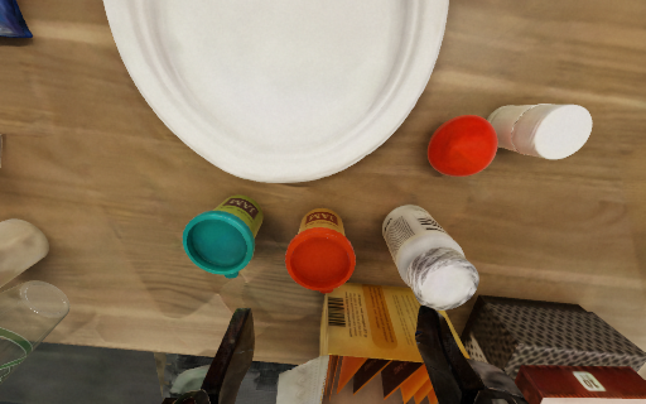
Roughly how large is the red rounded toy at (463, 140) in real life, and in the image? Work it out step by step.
Actual size ≈ 4.2 cm
Edge pixels: (463, 115), (463, 176)
Apparent size = 176 - 115 = 61 px
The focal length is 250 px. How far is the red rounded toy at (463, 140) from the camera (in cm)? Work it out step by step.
Distance = focal length · actual size / apparent size = 250 · 4.2 / 61 = 17.2 cm
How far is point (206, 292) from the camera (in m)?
0.27
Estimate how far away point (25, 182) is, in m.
0.22
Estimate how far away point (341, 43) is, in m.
0.18
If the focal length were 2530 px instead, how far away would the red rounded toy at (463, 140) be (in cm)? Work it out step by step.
Distance = focal length · actual size / apparent size = 2530 · 4.2 / 61 = 174.2 cm
